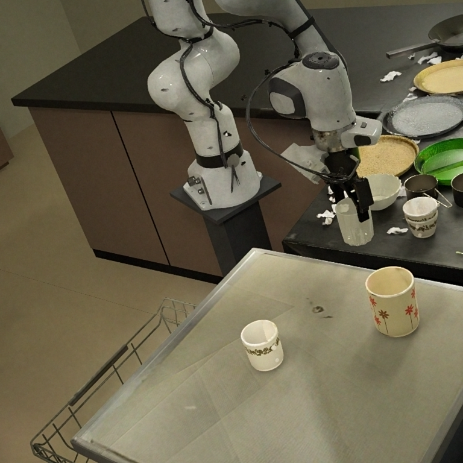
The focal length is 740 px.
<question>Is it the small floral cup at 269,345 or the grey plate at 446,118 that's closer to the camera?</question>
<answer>The small floral cup.</answer>
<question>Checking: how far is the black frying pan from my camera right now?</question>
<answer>2.32 meters.</answer>
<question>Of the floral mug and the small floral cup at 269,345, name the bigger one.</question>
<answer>The floral mug.</answer>
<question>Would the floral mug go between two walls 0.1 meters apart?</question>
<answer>Yes.</answer>
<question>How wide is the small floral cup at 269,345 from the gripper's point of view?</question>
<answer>0.06 meters.</answer>
